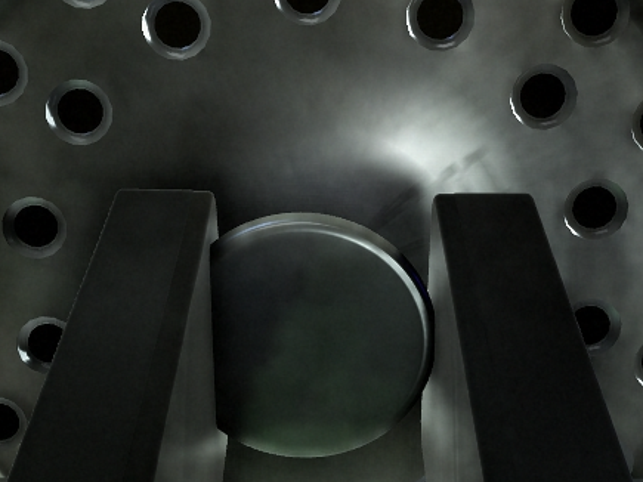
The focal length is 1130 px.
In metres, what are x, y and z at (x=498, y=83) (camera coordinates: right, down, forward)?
(0.013, -0.012, 0.085)

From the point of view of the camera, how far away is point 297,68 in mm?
85

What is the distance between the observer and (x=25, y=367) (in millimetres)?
92

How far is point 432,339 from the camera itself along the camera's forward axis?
76mm

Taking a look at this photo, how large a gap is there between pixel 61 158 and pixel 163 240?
0.02m

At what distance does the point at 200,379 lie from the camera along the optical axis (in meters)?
0.07

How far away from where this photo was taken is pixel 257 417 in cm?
7.8

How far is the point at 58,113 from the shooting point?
8.6cm

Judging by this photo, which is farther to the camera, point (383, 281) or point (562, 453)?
point (383, 281)

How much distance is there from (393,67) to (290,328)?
0.02m

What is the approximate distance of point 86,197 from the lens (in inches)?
3.46

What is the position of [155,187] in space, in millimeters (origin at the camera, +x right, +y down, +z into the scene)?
(-13, -4, 88)

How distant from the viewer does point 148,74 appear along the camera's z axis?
8.5 cm

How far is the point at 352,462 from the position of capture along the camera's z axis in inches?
3.73

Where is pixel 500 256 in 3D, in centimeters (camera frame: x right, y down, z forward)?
(1.1, 0.1, 6.9)

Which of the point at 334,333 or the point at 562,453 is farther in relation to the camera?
the point at 334,333

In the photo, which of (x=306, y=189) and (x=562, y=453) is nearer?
(x=562, y=453)

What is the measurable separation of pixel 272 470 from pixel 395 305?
26 mm

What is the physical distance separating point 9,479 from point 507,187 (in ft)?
0.16

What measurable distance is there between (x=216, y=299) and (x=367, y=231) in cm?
1.1
